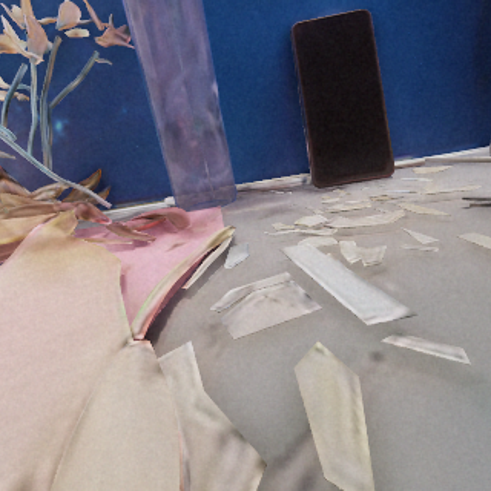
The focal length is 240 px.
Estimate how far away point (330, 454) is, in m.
0.034
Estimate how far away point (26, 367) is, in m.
0.050
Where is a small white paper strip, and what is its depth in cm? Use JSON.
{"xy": [333, 275], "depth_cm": 7.1}
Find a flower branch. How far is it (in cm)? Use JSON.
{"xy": [71, 19], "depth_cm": 20.3}
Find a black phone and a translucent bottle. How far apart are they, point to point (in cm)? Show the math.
Black phone: pixel (327, 108), depth ≈ 23.4 cm
Translucent bottle: pixel (172, 39), depth ≈ 17.5 cm
Gap across the image ≈ 13.4 cm
Depth gap = 23.4 - 17.5 = 5.9 cm
Total distance = √(gap across the image² + depth gap²) = √(13.4² + 5.9²) = 14.6 cm
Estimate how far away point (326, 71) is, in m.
0.234
